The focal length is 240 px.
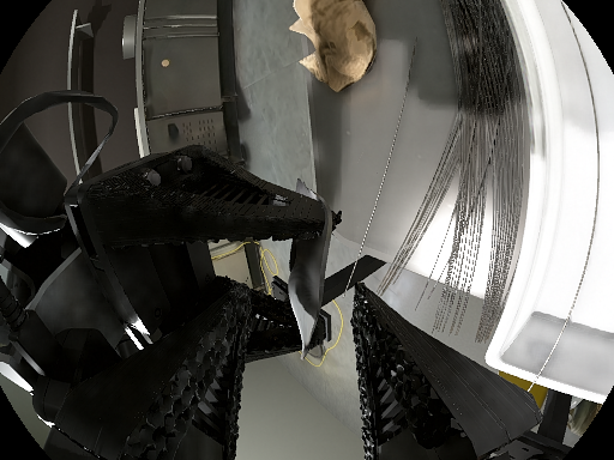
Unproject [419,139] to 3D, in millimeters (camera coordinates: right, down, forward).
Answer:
(116, -94, 215)

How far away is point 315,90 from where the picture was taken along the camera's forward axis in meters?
0.301

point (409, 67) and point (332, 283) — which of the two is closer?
point (409, 67)

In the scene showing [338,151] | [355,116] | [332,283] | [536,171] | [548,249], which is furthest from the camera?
[332,283]

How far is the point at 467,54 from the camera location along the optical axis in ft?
0.442

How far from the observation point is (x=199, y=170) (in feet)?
0.311

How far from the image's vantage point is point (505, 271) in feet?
0.563

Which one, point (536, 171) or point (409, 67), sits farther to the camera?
point (409, 67)

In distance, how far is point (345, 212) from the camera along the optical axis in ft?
1.110

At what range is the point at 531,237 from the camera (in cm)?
10.9

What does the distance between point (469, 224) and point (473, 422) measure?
0.226m

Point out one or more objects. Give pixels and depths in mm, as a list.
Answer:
- beige jagged chunk (347, 28): 190 mm

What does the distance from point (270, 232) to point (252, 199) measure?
1.9 cm

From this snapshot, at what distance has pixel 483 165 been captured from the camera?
166mm

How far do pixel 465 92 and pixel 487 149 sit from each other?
0.054m

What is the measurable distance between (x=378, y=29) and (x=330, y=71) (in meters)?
0.082

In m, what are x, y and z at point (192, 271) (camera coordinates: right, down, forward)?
(-0.065, 0.024, 0.123)

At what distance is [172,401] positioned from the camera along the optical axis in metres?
0.030
